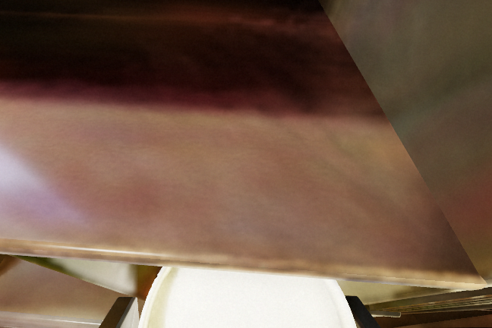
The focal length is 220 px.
* **fingertip approach distance the point at x=42, y=74 (centimetres):** 1.8
* **the point at x=73, y=312 side relative to gripper (left/right):** left
* **lateral move to align with the point at x=231, y=41 (centimetres; count right as positive):** -0.2
